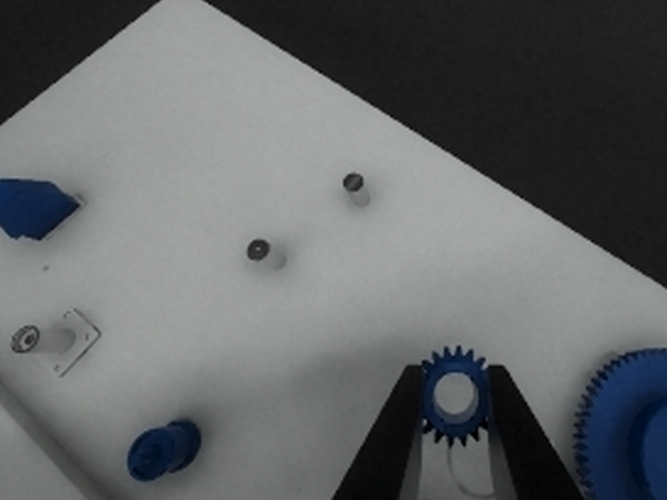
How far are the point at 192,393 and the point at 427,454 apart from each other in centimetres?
8.3

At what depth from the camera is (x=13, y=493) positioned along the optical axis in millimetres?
178

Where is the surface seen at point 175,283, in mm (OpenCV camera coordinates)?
(-54, 9, 192)

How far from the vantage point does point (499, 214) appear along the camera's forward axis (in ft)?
0.54

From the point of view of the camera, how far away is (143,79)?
0.727 feet

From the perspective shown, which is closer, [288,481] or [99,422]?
[288,481]

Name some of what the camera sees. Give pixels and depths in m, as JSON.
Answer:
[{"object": "small blue block", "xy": [50, 204], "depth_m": 0.198}, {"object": "small blue gear", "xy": [457, 425], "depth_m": 0.102}, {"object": "small blue cylinder", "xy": [182, 449], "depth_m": 0.166}, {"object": "large blue toothed wheel", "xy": [660, 491], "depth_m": 0.117}]

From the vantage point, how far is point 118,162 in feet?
0.70

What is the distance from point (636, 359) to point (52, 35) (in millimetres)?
309

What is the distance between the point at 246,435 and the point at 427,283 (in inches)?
3.05

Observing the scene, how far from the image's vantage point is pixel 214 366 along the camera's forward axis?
0.18m

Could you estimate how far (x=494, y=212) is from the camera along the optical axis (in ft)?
0.54

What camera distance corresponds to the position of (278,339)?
17.7cm

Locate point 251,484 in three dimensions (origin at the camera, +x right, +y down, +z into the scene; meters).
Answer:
(-0.021, 0.071, 0.168)

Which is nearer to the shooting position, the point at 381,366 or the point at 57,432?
the point at 381,366

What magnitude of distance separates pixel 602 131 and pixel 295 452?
0.17 metres

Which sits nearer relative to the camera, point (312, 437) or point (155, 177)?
point (312, 437)

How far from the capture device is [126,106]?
21.9 cm
